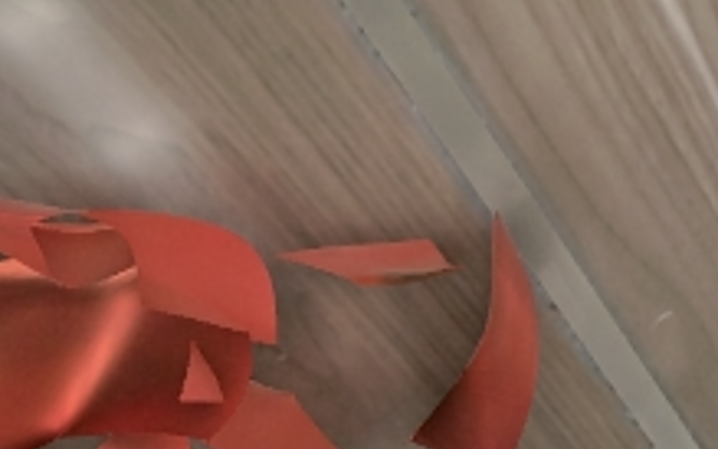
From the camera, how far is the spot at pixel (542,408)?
9 inches
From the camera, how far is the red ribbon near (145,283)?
7 inches
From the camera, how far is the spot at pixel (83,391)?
7 inches
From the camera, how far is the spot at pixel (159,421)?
6 inches
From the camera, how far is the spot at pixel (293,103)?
7 inches
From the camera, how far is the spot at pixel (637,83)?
7 inches
